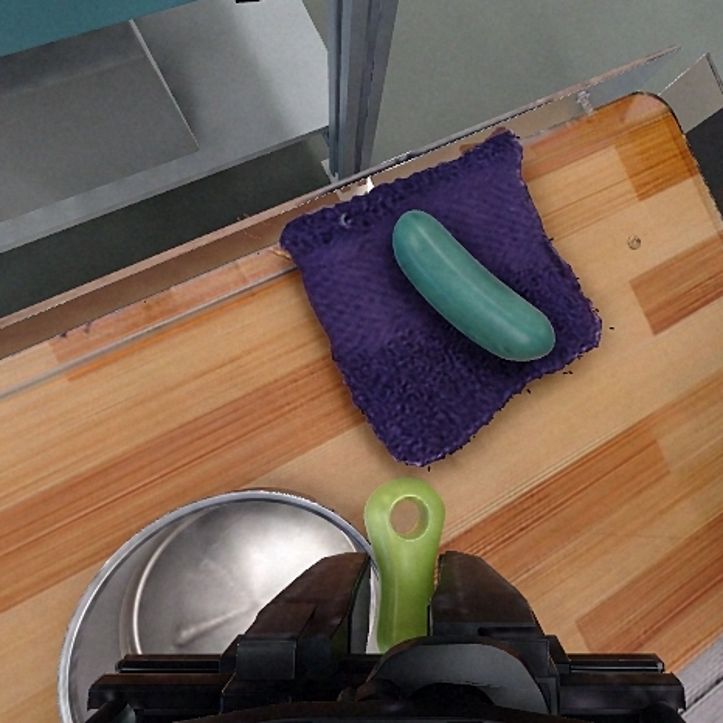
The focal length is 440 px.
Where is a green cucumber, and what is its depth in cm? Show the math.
Pixel: (425, 266)
Edge pixels: (394, 228), (541, 358)
Apparent span = √((541 − 394)² + (358 − 228)²) = 196 px
Actual span ≈ 7.1 cm
Depth = focal length × actual span / apparent span = 440 × 7.1 / 196 = 15.9 cm
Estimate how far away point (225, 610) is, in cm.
16.4
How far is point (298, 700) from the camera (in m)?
0.071
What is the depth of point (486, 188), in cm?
18.3
